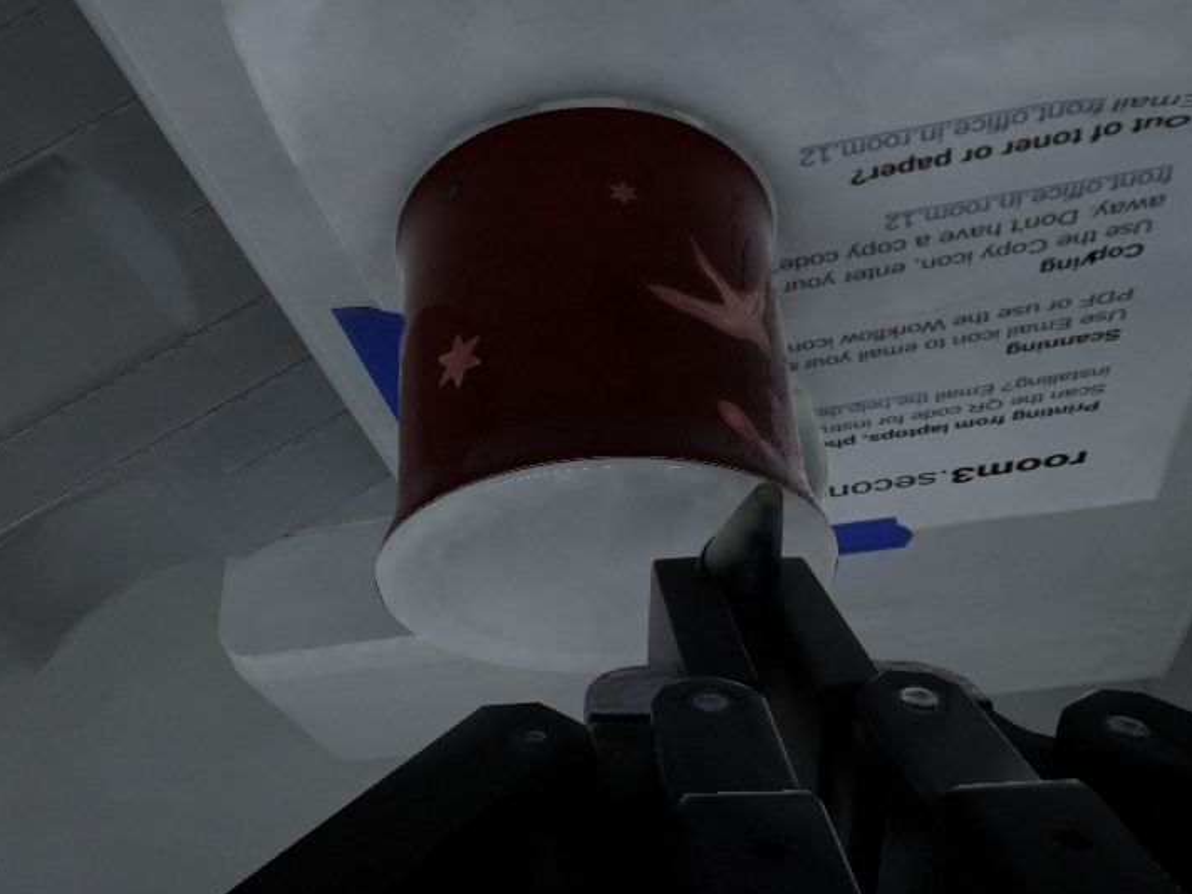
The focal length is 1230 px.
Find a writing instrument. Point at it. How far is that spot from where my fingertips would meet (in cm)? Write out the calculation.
Where the fingertips would meet: at (723, 621), depth ~ 17.0 cm
Writing instrument: at (753, 566), depth ~ 15.0 cm
Forward = object depth - fingertip depth = 15.0 - 17.0 = -2.0 cm
Right of the fingertips ~ 0.0 cm
Down from the fingertips ~ -0.9 cm
Total distance = sqrt(forward**2 + right**2 + down**2) = sqrt((-2.0)**2 + 0.0**2 + (-0.9)**2) = 2.2 cm
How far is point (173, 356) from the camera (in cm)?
43.7
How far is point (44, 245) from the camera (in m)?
0.40
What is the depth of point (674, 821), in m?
0.10
